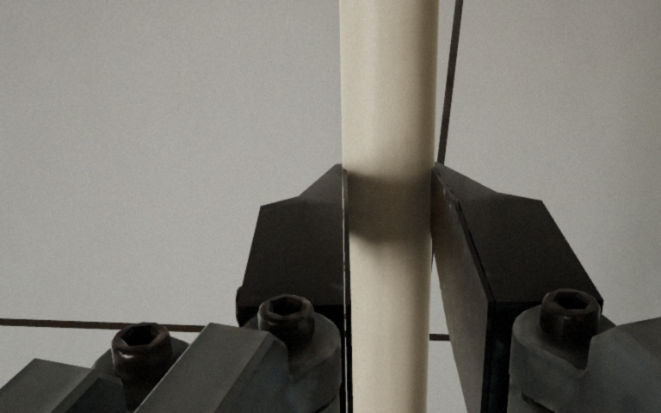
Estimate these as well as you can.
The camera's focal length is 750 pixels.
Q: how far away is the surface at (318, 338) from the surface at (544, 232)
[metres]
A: Estimated: 0.036 meters.
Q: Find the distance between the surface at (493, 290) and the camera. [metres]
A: I'd estimate 0.079 meters.
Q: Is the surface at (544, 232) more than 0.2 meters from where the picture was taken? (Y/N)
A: N
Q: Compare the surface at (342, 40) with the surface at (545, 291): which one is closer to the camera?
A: It looks like the surface at (545, 291) is nearer.
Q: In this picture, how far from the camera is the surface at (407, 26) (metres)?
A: Roughly 0.112 meters.
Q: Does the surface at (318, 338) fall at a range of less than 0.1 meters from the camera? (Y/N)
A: Y
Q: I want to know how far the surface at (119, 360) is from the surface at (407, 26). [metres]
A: roughly 0.069 meters
